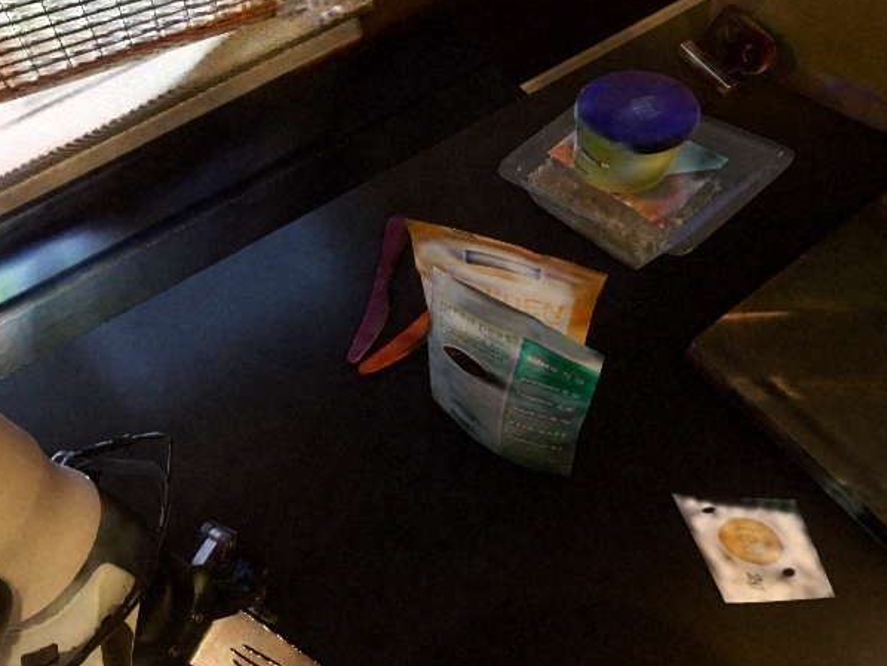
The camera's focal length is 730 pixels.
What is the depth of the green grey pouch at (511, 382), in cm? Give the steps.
Real size ≈ 12.4 cm
Edge pixels: (428, 341), (584, 419)
Size in pixels = √((584 − 428)² + (419 − 341)²) = 174 px
Depth = focal length × real size / size in pixels = 730 × 12.4 / 174 = 52.0 cm
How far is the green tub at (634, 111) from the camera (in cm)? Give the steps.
Real size ≈ 10.1 cm
Edge pixels: (574, 111), (700, 111)
Size in pixels = 700 − 574 = 126 px
Depth = focal length × real size / size in pixels = 730 × 10.1 / 126 = 58.5 cm
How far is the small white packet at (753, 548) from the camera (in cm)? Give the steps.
Real size ≈ 8.2 cm
Edge pixels: (753, 498), (753, 602)
Size in pixels = 602 − 498 = 104 px
Depth = focal length × real size / size in pixels = 730 × 8.2 / 104 = 57.6 cm
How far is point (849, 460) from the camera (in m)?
0.562
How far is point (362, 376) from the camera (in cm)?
66.9
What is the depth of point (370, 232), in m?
0.740
